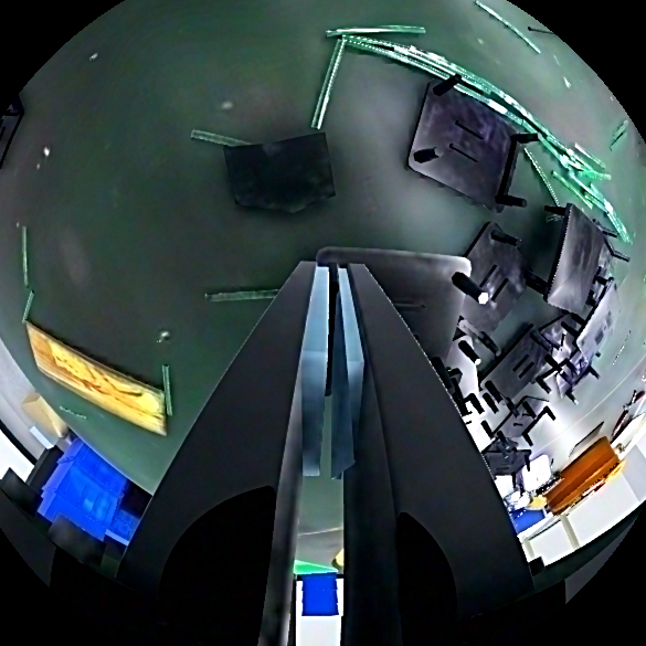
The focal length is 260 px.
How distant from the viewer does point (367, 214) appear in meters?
0.083

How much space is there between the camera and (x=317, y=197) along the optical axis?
71 millimetres

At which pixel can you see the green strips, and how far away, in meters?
[442, 64], 0.051 meters

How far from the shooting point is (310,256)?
8.9cm

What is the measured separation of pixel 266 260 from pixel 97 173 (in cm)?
8.5

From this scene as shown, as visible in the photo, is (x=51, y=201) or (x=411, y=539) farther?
(x=51, y=201)

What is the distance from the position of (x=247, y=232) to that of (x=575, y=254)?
0.438ft

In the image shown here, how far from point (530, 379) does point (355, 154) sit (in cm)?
15.2

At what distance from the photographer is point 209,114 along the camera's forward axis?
0.062m

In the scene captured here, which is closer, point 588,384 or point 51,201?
point 51,201

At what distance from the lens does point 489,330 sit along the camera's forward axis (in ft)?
0.340

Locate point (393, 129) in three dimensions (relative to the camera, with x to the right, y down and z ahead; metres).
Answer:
(0.024, -0.065, 0.068)

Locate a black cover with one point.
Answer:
(485, 162)

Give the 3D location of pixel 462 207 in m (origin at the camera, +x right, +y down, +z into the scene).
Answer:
(0.053, -0.043, 0.081)

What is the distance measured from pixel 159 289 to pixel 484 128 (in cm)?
14.2

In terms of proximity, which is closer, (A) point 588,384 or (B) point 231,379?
(B) point 231,379

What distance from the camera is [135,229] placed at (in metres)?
0.078

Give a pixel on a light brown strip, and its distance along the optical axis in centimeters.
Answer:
(105, 388), 11.3 centimeters

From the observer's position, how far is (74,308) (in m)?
0.091

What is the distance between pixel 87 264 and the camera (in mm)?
82
